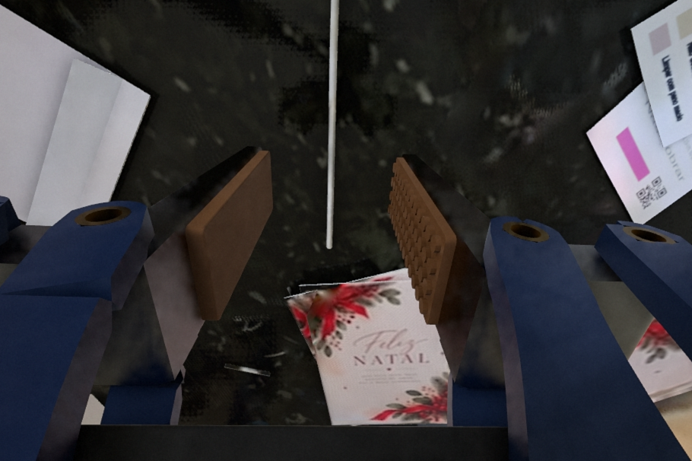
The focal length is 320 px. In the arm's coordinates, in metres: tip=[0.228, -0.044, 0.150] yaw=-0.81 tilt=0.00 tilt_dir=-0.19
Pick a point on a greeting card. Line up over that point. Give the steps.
Greeting card: at (303, 301)
Going straight down, the gripper lands at: (334, 141)
Error right in the picture ≈ -0.017 m
Error up in the picture ≈ -0.102 m
Picture right, in the arm's axes = (cos(yaw), sin(yaw)) = (cos(-0.81), sin(-0.81)) = (0.689, -0.724)
Picture up, in the arm's axes = (-sin(yaw), cos(yaw)) = (0.724, 0.689)
Move = error right · picture right + error up · picture up = -0.017 · (0.689, -0.724) + (-0.102) · (0.724, 0.689) = (-0.086, -0.058) m
Goal = tip + move = (0.228, -0.044) + (-0.086, -0.058) = (0.142, -0.102) m
Distance to move = √((-0.086)² + (-0.058)²) = 0.104 m
Lined up already (within 0.02 m)? 0.104 ≥ 0.02, so no
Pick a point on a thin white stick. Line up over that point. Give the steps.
Thin white stick: at (331, 169)
Going straight down, the gripper lands at: (334, 141)
Error right in the picture ≈ -0.001 m
Error up in the picture ≈ -0.016 m
Picture right, in the arm's axes = (cos(yaw), sin(yaw)) = (cos(-0.81), sin(-0.81)) = (0.689, -0.724)
Picture up, in the arm's axes = (-sin(yaw), cos(yaw)) = (0.724, 0.689)
Move = error right · picture right + error up · picture up = -0.001 · (0.689, -0.724) + (-0.016) · (0.724, 0.689) = (-0.012, -0.010) m
Goal = tip + move = (0.228, -0.044) + (-0.012, -0.010) = (0.216, -0.054) m
Distance to move = √((-0.012)² + (-0.010)²) = 0.016 m
Lined up already (within 0.02 m)? 0.016 < 0.02, so yes
